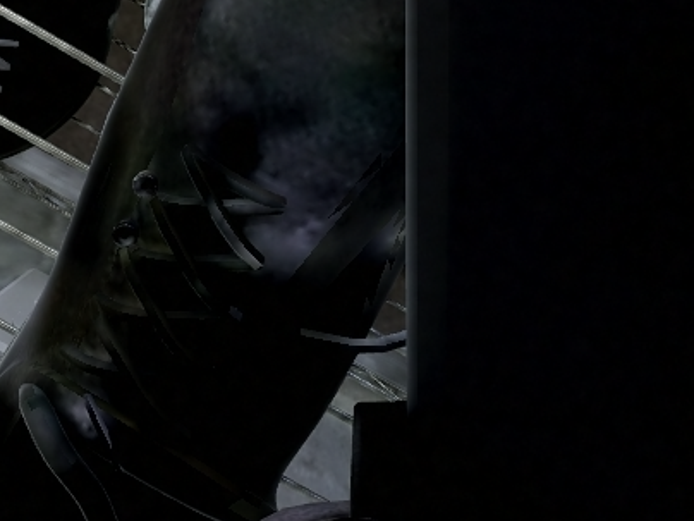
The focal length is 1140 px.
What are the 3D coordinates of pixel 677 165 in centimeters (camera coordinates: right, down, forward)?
(4.0, -1.1, 13.8)

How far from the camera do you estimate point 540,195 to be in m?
0.140

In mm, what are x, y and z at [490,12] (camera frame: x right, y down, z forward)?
(17, -29, 135)

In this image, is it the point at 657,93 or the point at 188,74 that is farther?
the point at 188,74

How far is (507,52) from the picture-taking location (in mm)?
136

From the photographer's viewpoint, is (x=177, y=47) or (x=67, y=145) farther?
(x=67, y=145)

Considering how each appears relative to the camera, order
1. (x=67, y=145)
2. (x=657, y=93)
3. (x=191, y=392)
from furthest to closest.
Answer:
1. (x=67, y=145)
2. (x=191, y=392)
3. (x=657, y=93)

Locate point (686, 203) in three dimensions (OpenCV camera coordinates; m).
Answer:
(0.042, -0.007, 0.139)

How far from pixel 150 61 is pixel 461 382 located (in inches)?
6.35

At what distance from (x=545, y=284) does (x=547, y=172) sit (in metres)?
0.014

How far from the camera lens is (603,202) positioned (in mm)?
140

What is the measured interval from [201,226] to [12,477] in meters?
0.129

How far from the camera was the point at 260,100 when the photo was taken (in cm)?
25.9

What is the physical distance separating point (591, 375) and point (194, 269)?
0.418ft

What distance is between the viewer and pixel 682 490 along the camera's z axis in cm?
14.9

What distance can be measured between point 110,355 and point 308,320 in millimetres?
48

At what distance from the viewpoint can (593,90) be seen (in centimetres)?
13.6

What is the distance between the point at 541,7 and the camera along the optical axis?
0.134 metres

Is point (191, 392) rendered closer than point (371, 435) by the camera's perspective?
No

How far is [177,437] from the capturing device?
0.257m

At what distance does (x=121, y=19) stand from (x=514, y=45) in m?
0.830

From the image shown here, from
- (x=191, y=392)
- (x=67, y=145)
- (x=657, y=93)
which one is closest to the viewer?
(x=657, y=93)

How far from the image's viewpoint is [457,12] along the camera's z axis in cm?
13.5
